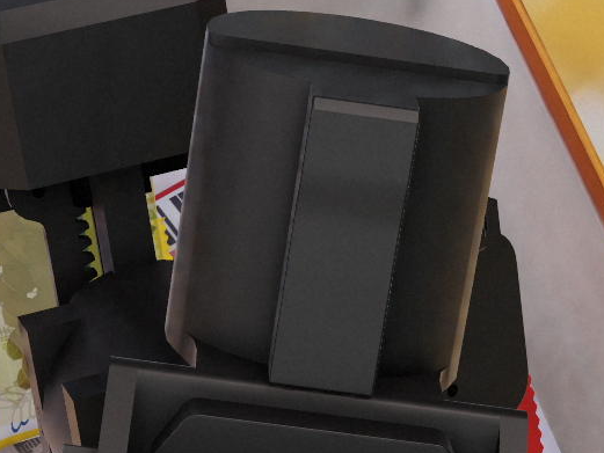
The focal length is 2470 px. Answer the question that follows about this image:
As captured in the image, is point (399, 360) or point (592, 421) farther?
point (592, 421)

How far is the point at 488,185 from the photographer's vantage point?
1.509 feet

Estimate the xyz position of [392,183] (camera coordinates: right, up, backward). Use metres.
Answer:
(0.016, 0.007, -0.427)

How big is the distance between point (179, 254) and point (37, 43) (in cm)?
8.4

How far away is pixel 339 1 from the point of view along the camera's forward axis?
747mm

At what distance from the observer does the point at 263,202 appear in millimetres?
442

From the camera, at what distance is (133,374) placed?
0.437 meters

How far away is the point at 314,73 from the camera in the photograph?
441 millimetres

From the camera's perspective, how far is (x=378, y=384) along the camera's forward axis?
0.447m

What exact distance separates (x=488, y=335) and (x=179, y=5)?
0.106 meters

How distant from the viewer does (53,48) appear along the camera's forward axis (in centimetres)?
52.9

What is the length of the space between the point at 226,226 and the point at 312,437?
0.142 ft

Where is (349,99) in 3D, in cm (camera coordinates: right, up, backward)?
(0.8, 2.2, -42.5)

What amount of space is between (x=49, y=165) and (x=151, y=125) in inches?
0.95

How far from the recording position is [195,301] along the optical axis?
0.456 meters

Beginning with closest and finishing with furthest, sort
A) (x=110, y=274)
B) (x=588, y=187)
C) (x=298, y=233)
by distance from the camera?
(x=298, y=233), (x=110, y=274), (x=588, y=187)

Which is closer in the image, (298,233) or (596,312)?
(298,233)

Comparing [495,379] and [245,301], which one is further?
[495,379]

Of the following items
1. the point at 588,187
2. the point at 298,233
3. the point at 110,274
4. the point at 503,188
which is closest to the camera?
the point at 298,233

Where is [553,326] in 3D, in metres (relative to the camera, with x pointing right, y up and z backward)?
(0.074, -0.029, -0.722)

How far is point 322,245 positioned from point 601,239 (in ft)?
0.830

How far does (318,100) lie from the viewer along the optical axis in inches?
16.67
